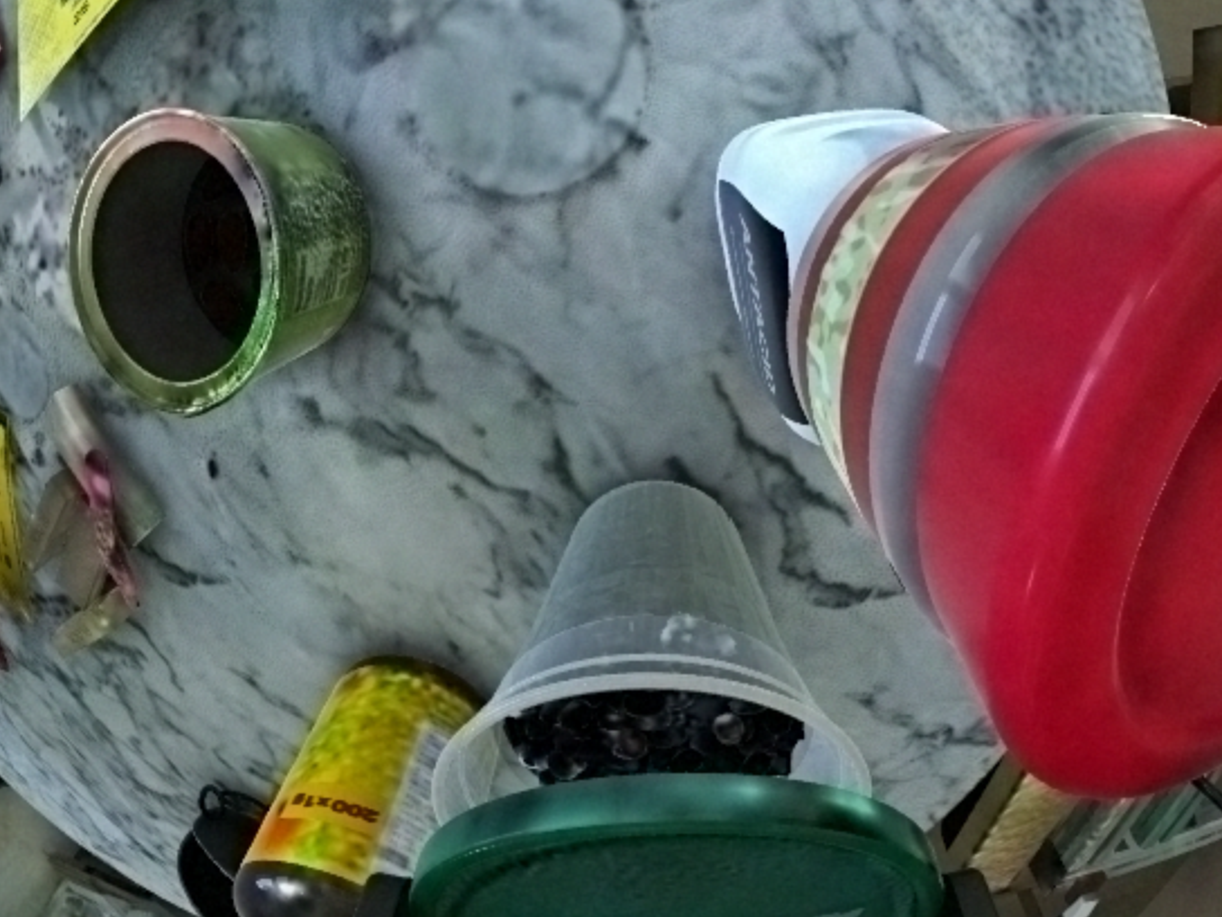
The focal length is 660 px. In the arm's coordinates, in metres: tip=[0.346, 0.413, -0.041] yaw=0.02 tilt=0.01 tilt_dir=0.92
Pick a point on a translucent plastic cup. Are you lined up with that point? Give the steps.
Translucent plastic cup: at (688, 621)
Where the gripper would land: (671, 655)
Error right in the picture ≈ 0.004 m
Error up in the picture ≈ 0.015 m
Picture right, in the arm's axes = (cos(yaw), sin(yaw)) = (cos(0.02), sin(0.02)) = (1.000, 0.020)
Picture up, in the arm's axes = (-sin(yaw), cos(yaw)) = (-0.020, 1.000)
Move = error right · picture right + error up · picture up = 0.004 · (1.000, 0.020) + 0.015 · (-0.020, 1.000) = (0.004, 0.015) m
Goal = tip + move = (0.346, 0.413) + (0.004, 0.015) = (0.350, 0.428) m
Distance to move = √(0.004² + 0.015²) = 0.016 m
Lined up (within 0.02 m)? 0.016 < 0.02, so yes
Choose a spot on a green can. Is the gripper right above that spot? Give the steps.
Green can: at (165, 342)
Where the gripper would land: (671, 655)
Error right in the picture ≈ -0.171 m
Error up in the picture ≈ 0.065 m
Picture right, in the arm's axes = (cos(yaw), sin(yaw)) = (cos(0.02), sin(0.02)) = (1.000, 0.020)
Picture up, in the arm's axes = (-sin(yaw), cos(yaw)) = (-0.020, 1.000)
Move = error right · picture right + error up · picture up = -0.171 · (1.000, 0.020) + 0.065 · (-0.020, 1.000) = (-0.172, 0.062) m
Goal = tip + move = (0.346, 0.413) + (-0.172, 0.062) = (0.174, 0.475) m
Distance to move = √((-0.172)² + 0.062²) = 0.183 m
Lined up (within 0.02 m)? 0.183 ≥ 0.02, so no
